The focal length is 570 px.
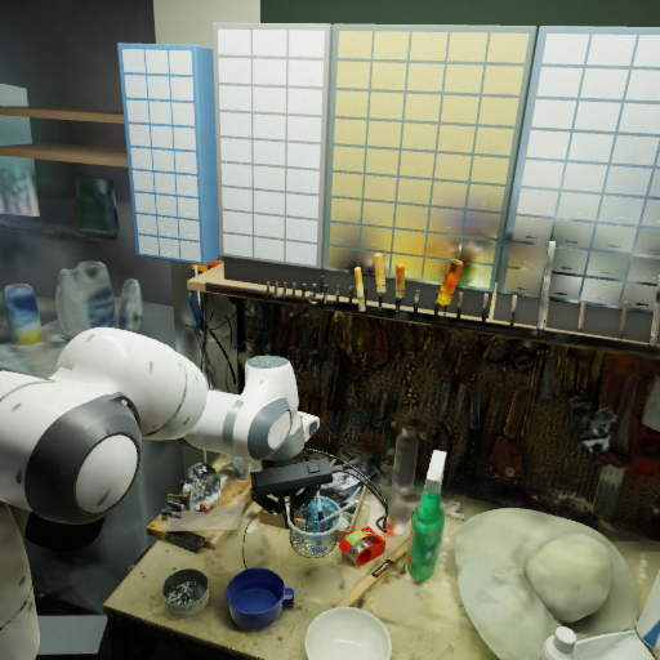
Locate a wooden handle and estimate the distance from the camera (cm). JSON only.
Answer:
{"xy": [392, 560], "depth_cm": 115.3}

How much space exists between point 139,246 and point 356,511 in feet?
2.42

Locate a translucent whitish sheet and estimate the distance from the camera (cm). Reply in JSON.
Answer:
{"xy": [204, 512], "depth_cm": 123.4}

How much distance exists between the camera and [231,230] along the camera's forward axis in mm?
1118

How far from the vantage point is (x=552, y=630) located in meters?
0.99

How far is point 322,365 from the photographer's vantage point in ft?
4.49

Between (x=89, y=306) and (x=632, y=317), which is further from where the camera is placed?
(x=89, y=306)

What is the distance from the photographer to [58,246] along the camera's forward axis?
2490 millimetres

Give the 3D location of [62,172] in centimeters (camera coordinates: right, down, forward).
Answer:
(-110.9, -65.5, 234.7)

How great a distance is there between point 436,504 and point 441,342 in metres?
0.36

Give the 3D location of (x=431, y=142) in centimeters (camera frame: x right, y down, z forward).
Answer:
(16.9, -31.4, 94.6)

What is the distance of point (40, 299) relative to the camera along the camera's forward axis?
2.47 metres

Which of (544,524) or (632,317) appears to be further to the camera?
(544,524)

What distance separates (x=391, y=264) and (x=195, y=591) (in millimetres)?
719

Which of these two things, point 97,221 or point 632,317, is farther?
point 97,221

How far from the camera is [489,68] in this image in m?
0.88

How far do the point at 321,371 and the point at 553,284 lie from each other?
602mm

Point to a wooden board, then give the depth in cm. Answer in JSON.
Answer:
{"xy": [208, 535], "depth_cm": 119.2}

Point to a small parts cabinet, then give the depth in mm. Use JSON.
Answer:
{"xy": [275, 71], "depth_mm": 985}

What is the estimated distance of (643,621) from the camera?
40.00 inches

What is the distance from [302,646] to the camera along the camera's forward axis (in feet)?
3.22
